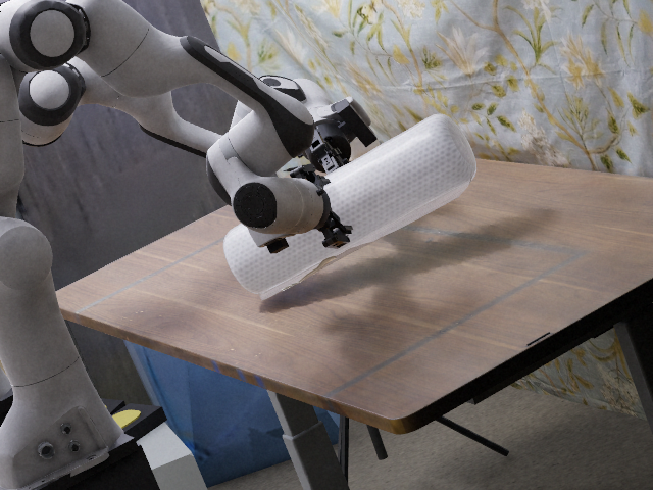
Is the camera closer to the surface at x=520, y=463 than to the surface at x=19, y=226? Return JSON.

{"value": false}

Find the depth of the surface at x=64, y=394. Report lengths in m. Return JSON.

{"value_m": 3.37}

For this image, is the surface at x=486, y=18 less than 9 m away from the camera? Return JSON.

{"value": true}

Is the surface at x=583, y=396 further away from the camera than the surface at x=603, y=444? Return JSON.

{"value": false}

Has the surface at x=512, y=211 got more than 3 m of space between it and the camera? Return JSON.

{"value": true}

